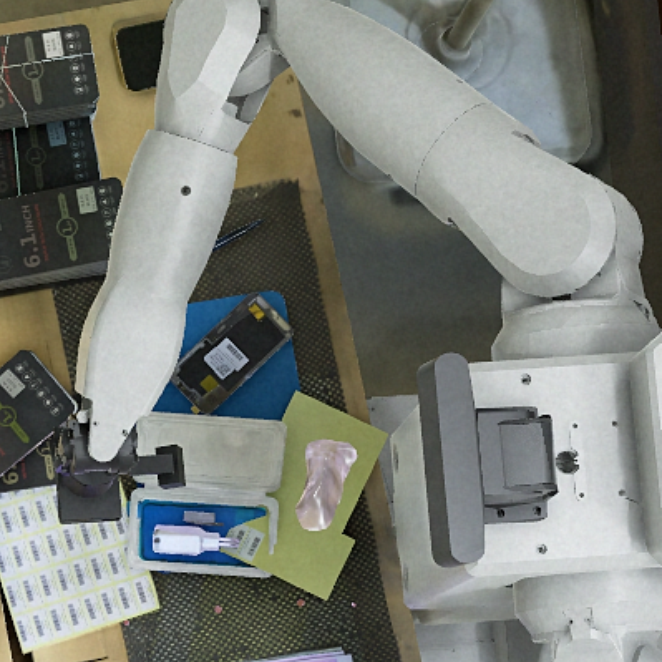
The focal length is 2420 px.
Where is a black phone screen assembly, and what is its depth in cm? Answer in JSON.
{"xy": [196, 367], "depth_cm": 277.8}
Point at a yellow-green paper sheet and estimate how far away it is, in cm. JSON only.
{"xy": [309, 558], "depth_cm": 273.9}
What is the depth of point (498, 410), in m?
2.070
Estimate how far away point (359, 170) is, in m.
3.583
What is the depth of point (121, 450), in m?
2.423
